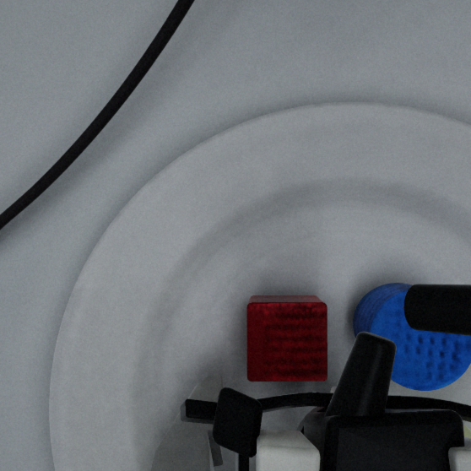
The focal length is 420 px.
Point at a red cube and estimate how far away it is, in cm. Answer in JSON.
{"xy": [272, 328], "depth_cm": 10.5}
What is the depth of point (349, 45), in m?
0.129
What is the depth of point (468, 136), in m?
0.115
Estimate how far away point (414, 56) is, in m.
0.129
